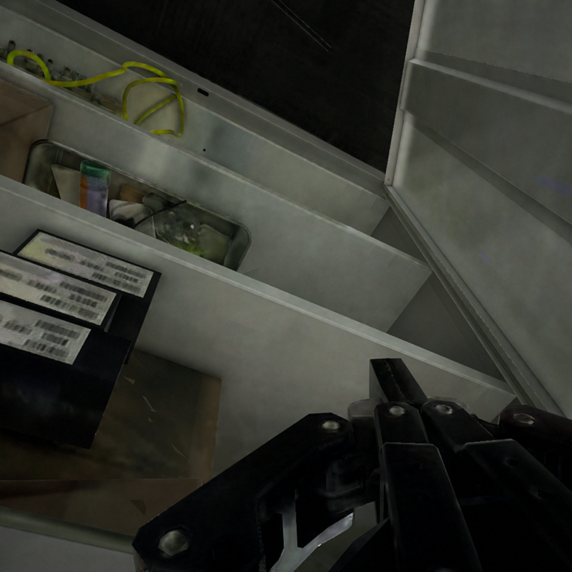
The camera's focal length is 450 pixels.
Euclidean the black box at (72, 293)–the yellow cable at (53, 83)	21.6 inches
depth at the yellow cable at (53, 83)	28.8 inches
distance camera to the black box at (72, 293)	13.7 inches
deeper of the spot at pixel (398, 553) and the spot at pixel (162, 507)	The spot at pixel (162, 507)
